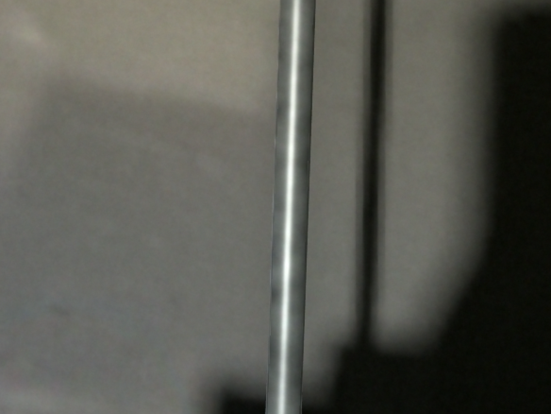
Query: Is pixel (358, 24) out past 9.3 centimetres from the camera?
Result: Yes
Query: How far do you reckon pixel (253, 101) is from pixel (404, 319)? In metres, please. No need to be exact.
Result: Somewhere around 0.05 metres.
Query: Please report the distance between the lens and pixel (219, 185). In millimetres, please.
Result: Depth: 166 millimetres.
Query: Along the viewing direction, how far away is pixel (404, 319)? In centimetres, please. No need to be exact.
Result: Depth: 16 centimetres.
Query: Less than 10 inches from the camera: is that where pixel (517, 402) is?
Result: Yes
